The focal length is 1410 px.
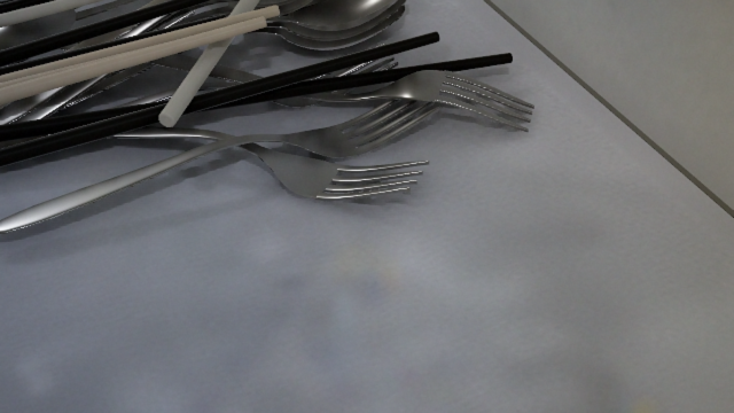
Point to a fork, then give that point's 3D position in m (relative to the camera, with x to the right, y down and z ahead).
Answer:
(431,79), at (0.027, -0.052, 0.584)

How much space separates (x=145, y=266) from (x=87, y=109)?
0.409 ft

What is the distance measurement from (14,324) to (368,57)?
0.612 feet

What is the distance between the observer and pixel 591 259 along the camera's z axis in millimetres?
502

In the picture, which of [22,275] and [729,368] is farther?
[22,275]

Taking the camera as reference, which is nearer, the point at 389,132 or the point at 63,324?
the point at 63,324

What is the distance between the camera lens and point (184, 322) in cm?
48.8

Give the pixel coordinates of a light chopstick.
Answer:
(12, 93)

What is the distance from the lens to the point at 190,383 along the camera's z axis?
461 mm

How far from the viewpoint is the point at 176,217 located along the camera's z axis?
0.542 m

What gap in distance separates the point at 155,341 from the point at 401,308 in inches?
3.35

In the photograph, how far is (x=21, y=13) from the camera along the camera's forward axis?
622 mm

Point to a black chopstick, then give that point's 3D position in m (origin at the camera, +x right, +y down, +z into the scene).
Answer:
(239, 88), at (-0.053, -0.048, 0.580)

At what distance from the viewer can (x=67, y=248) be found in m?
0.529

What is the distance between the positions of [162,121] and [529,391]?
0.653ft

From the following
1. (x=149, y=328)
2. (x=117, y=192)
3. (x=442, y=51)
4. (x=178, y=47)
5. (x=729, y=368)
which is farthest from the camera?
(x=442, y=51)

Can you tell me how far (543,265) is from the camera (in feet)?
1.646

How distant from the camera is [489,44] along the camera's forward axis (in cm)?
64.1

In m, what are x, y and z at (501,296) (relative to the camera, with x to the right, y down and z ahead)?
(0.047, 0.031, 0.489)

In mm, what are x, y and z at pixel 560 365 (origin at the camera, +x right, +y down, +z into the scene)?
(63, 51, 457)
